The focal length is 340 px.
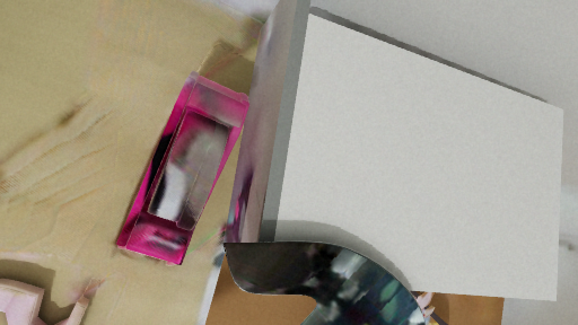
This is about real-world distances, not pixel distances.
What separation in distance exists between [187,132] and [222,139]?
2.6 centimetres

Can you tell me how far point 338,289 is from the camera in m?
0.256

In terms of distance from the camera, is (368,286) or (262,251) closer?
(262,251)

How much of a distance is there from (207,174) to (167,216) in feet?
0.162

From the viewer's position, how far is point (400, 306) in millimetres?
269

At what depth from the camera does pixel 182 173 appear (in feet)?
0.764

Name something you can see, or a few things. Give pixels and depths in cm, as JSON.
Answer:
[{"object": "dark curved scrap", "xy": [342, 270], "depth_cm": 25.3}]

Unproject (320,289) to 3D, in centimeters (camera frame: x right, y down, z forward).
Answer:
(2.3, 9.5, 25.3)

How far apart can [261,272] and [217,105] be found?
128 mm

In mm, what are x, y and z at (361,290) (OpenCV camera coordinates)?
(56, 99, 260)

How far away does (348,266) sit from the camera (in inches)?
10.00

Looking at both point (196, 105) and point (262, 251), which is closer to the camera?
point (262, 251)

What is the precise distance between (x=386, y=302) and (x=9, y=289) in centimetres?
30.4

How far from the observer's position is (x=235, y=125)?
0.853 ft

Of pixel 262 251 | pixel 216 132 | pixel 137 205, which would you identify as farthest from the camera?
pixel 137 205

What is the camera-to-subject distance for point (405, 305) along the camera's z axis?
271mm

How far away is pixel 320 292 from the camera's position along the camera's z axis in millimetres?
254

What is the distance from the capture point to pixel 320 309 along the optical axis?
259 millimetres
